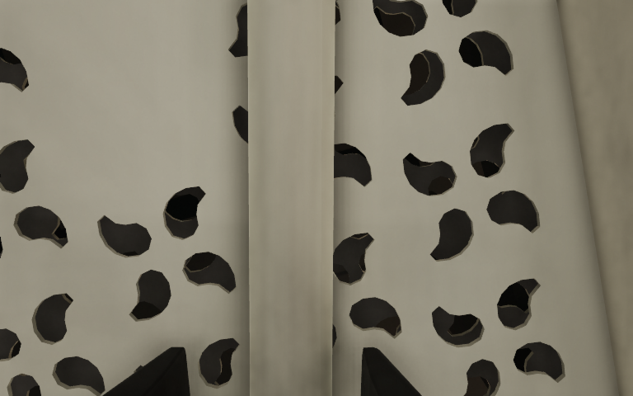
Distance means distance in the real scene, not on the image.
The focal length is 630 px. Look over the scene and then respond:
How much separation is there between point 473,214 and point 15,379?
0.131 m

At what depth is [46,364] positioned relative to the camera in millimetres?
136

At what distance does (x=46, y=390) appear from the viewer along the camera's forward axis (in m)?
0.137

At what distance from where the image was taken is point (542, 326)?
0.135 m

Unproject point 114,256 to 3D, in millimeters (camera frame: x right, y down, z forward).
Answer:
(-43, 12, 133)

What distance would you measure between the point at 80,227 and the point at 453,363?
8.4 centimetres

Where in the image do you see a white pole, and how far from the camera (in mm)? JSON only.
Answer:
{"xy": [294, 348], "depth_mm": 119}

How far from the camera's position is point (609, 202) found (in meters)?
0.123

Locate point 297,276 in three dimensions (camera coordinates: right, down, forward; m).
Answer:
(-0.004, 0.015, 0.117)

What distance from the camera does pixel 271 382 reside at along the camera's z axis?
120mm

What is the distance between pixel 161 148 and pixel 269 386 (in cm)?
5.3

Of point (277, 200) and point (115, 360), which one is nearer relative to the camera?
point (277, 200)

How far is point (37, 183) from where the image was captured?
0.132 m

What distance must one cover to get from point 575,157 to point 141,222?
0.091 meters

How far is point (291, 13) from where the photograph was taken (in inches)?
4.40

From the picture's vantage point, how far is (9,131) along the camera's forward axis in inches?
5.14
